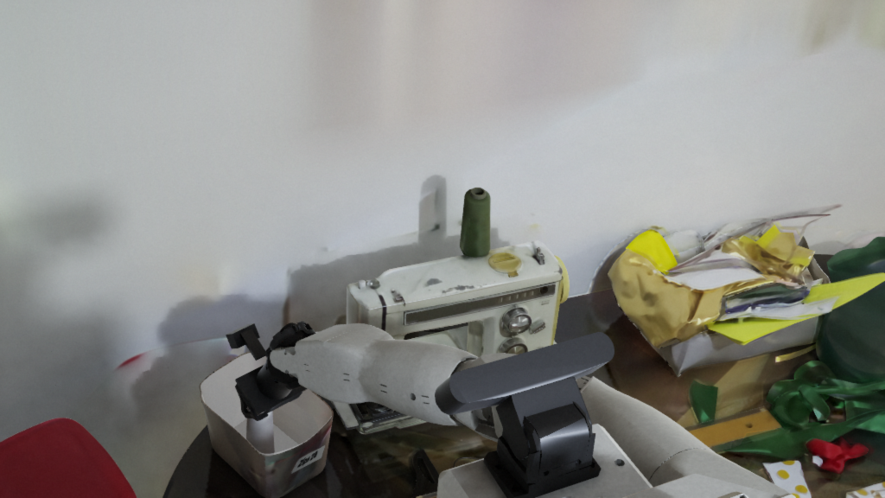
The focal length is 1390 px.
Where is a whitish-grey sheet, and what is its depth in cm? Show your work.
Position in the image: (786, 314)
Opposite edges: (719, 319), (833, 306)
Size in the image = sqrt((833 - 719)^2 + (319 - 306)^2) = 115 px
Actual size ≈ 19.6 cm
Distance from the camera = focal length * actual size / size in the image = 1390 * 19.6 / 115 = 236.9 cm
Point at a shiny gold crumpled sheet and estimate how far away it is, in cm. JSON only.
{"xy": [766, 256], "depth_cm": 262.2}
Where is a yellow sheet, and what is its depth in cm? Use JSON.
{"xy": [737, 328], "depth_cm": 238.0}
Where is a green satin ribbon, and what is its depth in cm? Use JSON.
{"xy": [800, 390], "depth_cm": 245.3}
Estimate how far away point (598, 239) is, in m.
2.61
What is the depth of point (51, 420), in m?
2.01
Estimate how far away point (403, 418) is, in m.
2.26
